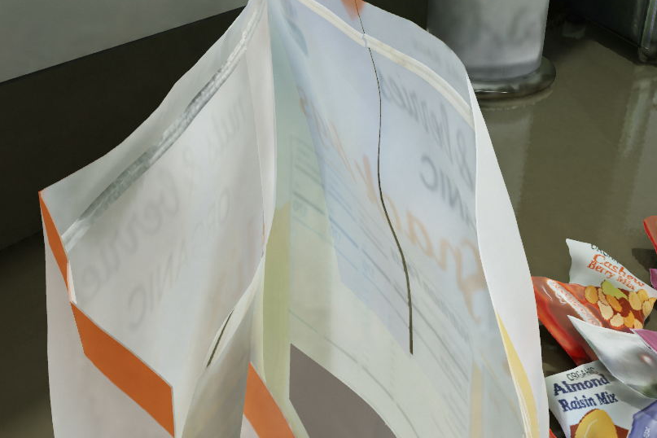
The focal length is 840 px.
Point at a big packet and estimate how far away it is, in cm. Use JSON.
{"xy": [173, 201], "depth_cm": 17.3}
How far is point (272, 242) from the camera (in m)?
0.35
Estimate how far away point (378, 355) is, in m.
0.32
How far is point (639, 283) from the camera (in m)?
0.52
